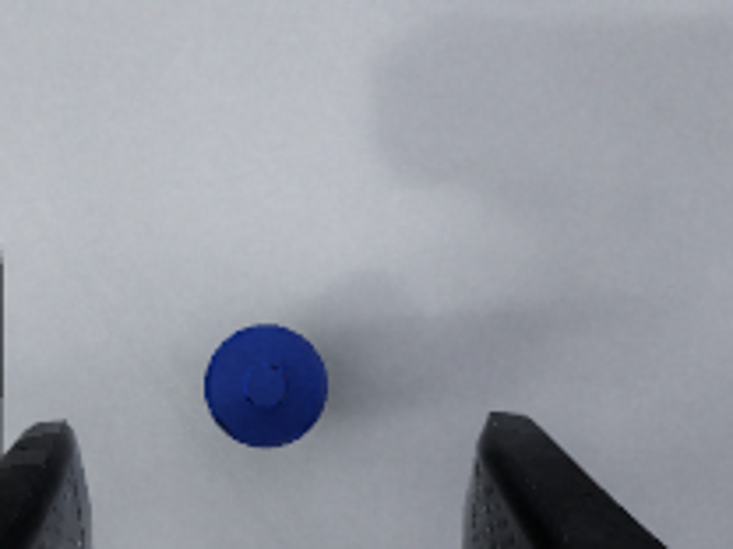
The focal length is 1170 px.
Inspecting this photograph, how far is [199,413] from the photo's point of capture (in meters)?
0.175

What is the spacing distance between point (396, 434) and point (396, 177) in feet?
0.128

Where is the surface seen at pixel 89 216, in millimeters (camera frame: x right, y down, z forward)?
(-42, -9, 176)

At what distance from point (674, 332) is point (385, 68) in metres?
0.060

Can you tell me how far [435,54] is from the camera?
18.2 cm

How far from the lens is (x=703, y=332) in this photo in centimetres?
18.1

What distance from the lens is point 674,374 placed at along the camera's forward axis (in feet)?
0.593

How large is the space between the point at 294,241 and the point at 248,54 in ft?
0.098

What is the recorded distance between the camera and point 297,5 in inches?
7.13

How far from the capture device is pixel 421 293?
0.587ft

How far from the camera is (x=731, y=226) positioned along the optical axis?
0.183 metres

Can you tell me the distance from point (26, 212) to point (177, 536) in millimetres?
54

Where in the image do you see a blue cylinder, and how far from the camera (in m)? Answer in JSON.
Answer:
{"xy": [276, 402], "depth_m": 0.130}

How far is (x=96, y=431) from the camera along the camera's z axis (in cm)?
17.4

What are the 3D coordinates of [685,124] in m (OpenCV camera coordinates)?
(0.049, -0.023, 0.184)
